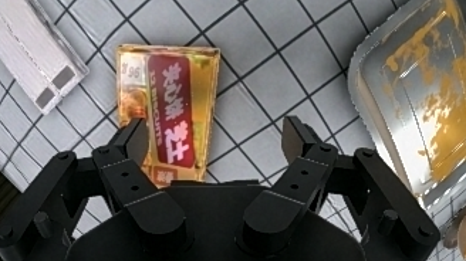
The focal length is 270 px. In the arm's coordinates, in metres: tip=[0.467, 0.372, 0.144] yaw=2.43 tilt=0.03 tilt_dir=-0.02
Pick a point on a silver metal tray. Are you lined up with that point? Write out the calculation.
Silver metal tray: at (441, 41)
Where the gripper would land: (216, 93)
Gap right in the image ≈ 0.217 m
Gap up in the image ≈ 0.061 m
Image right, in the arm's axes = (cos(yaw), sin(yaw)) = (cos(2.43), sin(2.43)) = (-0.757, 0.653)
Image up, in the arm's axes = (-sin(yaw), cos(yaw)) = (-0.653, -0.757)
Move = gap right × image right + gap up × image up = 0.217 × (-0.757, 0.653) + 0.061 × (-0.653, -0.757) = (-0.204, 0.096) m
Target = tip + move = (0.467, 0.372) + (-0.204, 0.096) = (0.263, 0.468) m
Length of the move = √((-0.204)² + 0.096²) = 0.225 m
Lined up (within 0.02 m)? 0.225 ≥ 0.02, so no
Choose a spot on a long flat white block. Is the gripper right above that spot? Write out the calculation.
Long flat white block: at (20, 30)
Where the gripper would land: (216, 93)
Gap right in the image ≈ -0.169 m
Gap up in the image ≈ 0.068 m
Image right, in the arm's axes = (cos(yaw), sin(yaw)) = (cos(2.43), sin(2.43)) = (-0.757, 0.653)
Image up, in the arm's axes = (-sin(yaw), cos(yaw)) = (-0.653, -0.757)
Move = gap right × image right + gap up × image up = -0.169 × (-0.757, 0.653) + 0.068 × (-0.653, -0.757) = (0.084, -0.162) m
Target = tip + move = (0.467, 0.372) + (0.084, -0.162) = (0.551, 0.210) m
Length of the move = √(0.084² + (-0.162)²) = 0.182 m
Lined up (within 0.02 m)? 0.182 ≥ 0.02, so no
